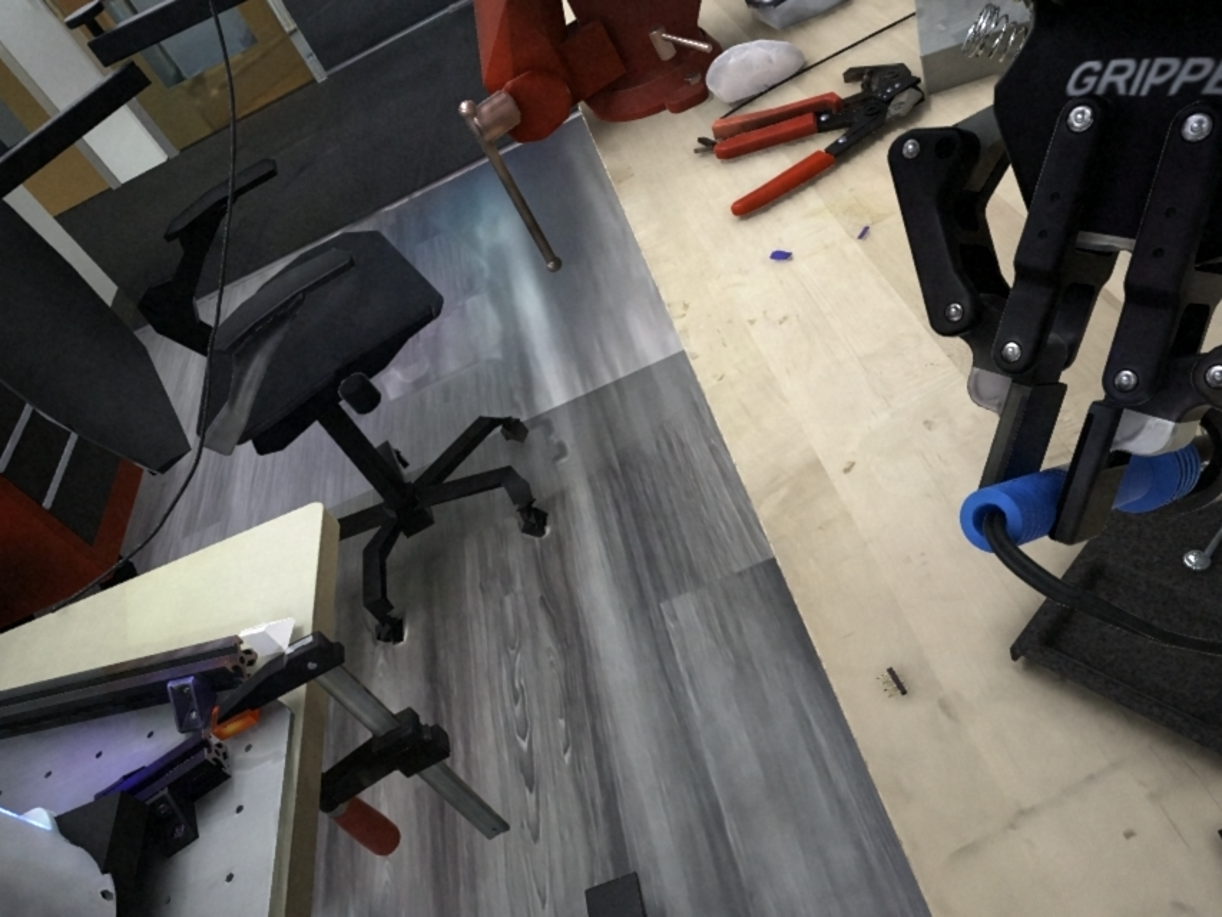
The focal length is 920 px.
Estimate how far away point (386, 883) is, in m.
1.516
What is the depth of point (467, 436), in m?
2.032
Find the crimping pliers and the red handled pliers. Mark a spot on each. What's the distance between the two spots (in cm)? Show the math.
Crimping pliers: pixel (868, 76), depth ≈ 74.9 cm
Red handled pliers: pixel (729, 148), depth ≈ 76.2 cm
Gap across the image ≈ 12.4 cm
Depth gap = 76.2 − 74.9 = 1.3 cm
Total distance = √(gap across the image² + depth gap²) = √(12.4² + 1.3²) = 12.5 cm
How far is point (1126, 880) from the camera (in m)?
0.329
